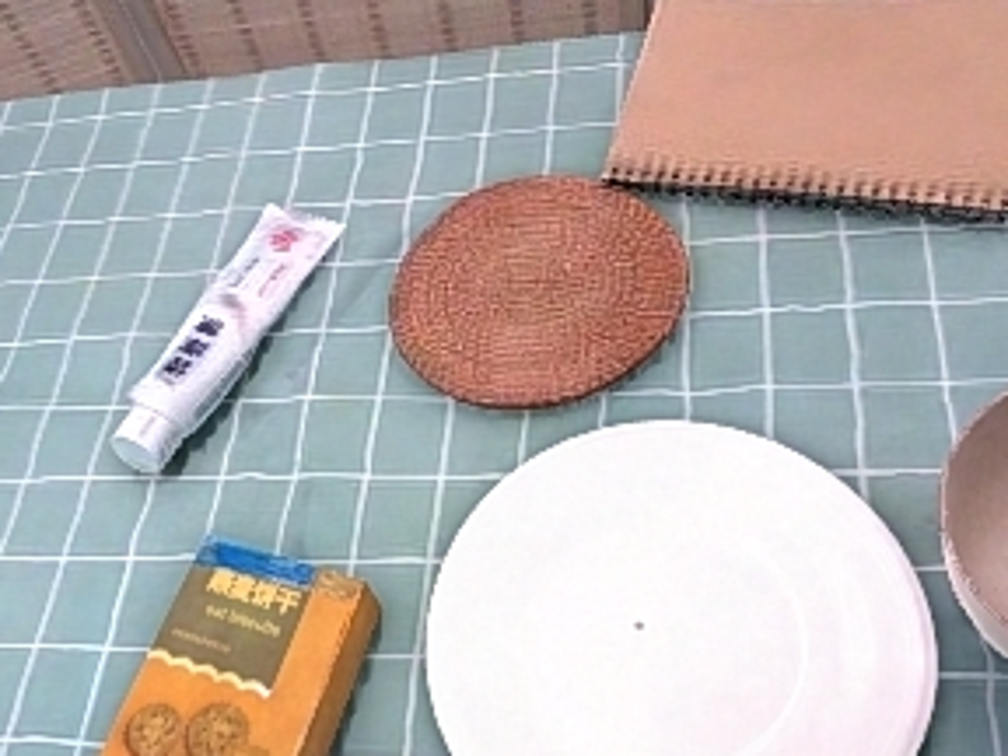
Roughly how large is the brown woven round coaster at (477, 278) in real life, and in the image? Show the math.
True size ≈ 15.7 cm
Edge pixels: (392, 292), (689, 292)
Apparent size = 689 − 392 = 297 px
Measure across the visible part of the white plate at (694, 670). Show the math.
True size ≈ 20.5 cm
Edge pixels: (427, 654), (937, 654)
Apparent size = 937 − 427 = 510 px
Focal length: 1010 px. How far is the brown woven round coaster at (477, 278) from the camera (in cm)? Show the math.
Distance = focal length × true size ÷ apparent size = 1010 × 15.7 ÷ 297 = 53.4 cm
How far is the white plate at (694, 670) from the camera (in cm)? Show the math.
Distance = focal length × true size ÷ apparent size = 1010 × 20.5 ÷ 510 = 40.6 cm
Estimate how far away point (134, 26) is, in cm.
97.6
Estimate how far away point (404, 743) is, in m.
0.43
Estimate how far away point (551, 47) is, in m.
0.62
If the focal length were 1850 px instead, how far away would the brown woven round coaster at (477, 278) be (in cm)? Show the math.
Distance = focal length × true size ÷ apparent size = 1850 × 15.7 ÷ 297 = 97.8 cm
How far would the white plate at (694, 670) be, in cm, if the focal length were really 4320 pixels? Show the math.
Distance = focal length × true size ÷ apparent size = 4320 × 20.5 ÷ 510 = 173.6 cm
